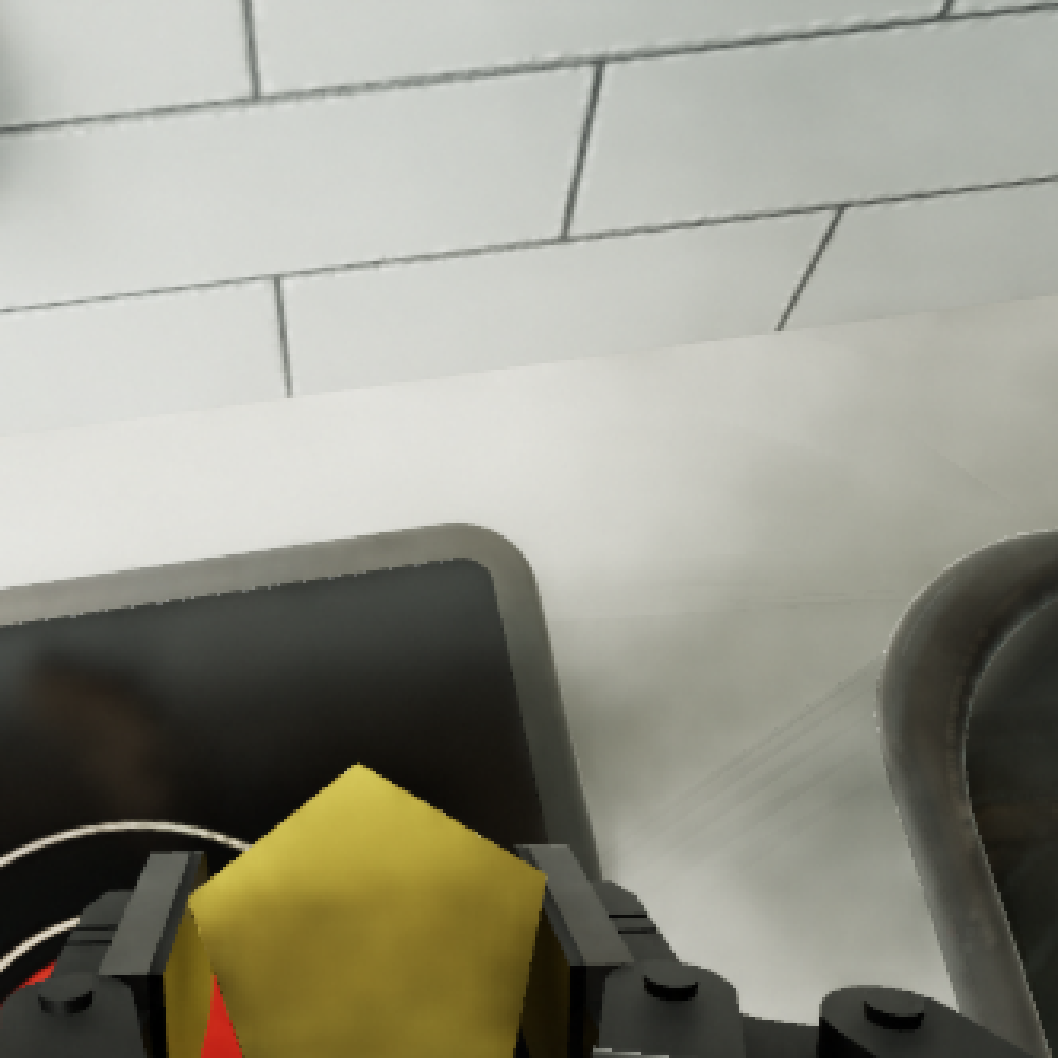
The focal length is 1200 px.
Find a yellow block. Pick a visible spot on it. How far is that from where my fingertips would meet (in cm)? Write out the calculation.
Where the fingertips would meet: pixel (362, 936), depth ≈ 15.2 cm
Yellow block: pixel (333, 906), depth ≈ 13.1 cm
Forward = object depth - fingertip depth = 13.1 - 15.2 = -2.1 cm
Right of the fingertips ≈ -0.3 cm
Down from the fingertips ≈ -0.8 cm
Total distance = sqrt(forward^2 + right^2 + down^2) = sqrt((-2.1)^2 + (-0.3)^2 + (-0.8)^2) = 2.3 cm
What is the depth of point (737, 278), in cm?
22.2
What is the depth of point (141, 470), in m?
0.233
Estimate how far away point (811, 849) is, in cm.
20.4
